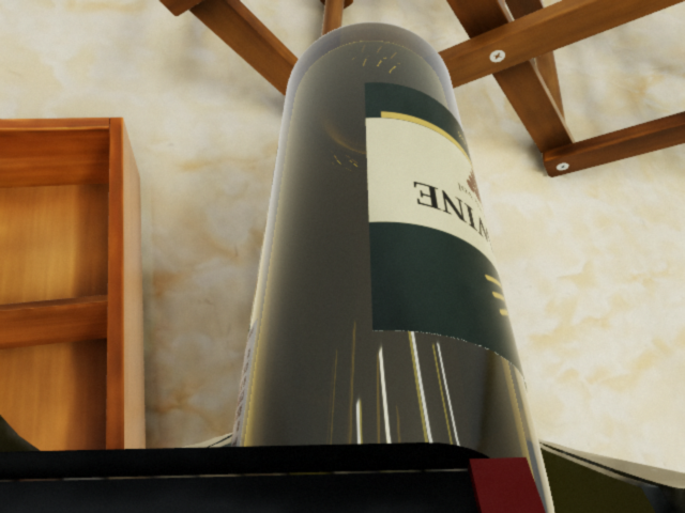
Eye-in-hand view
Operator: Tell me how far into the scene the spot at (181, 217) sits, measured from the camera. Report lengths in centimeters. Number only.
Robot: 27.7
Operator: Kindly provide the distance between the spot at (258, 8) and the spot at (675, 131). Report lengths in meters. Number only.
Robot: 0.275
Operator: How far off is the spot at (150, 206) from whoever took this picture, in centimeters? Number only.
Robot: 27.7
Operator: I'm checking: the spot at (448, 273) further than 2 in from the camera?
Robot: Yes
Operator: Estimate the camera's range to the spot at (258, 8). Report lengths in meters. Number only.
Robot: 0.360
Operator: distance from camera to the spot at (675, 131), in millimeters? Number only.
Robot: 293
